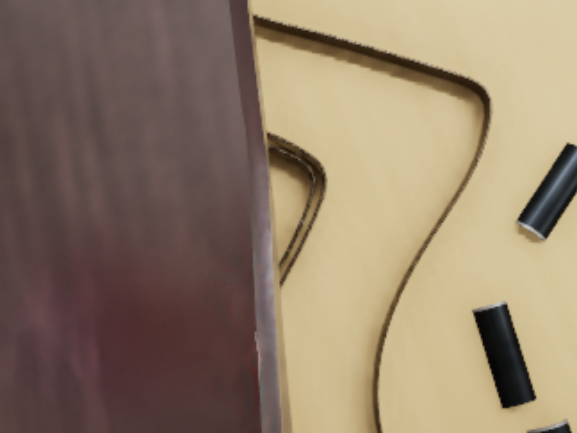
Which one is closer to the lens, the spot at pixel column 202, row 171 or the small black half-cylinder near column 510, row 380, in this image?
the spot at pixel column 202, row 171
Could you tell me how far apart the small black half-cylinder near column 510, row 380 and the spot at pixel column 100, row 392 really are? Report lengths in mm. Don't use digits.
one hundred ten millimetres
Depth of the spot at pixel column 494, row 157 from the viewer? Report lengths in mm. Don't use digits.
two hundred fifteen millimetres
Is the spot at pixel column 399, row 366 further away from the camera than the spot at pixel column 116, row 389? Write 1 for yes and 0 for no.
1
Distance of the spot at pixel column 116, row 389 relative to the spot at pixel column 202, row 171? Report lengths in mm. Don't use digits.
thirty-six millimetres
